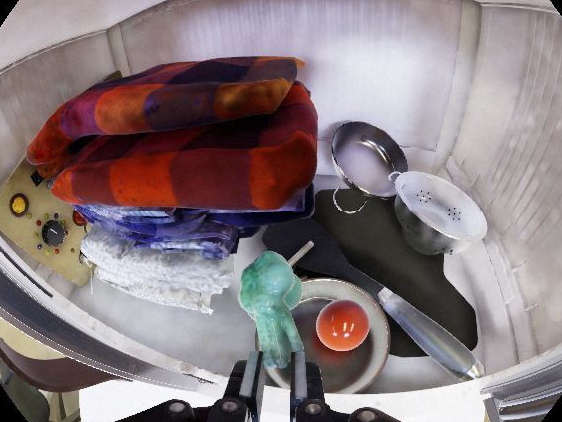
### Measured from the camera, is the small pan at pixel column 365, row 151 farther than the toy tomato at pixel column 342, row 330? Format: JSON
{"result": true}

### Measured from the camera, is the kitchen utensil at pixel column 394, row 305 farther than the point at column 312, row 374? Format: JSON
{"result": true}

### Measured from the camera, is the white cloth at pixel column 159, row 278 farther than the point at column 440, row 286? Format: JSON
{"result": false}

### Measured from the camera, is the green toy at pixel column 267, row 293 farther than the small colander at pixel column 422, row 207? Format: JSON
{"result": false}

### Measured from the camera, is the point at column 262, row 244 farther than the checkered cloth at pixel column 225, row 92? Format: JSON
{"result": true}

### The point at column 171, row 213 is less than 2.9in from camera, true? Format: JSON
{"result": false}

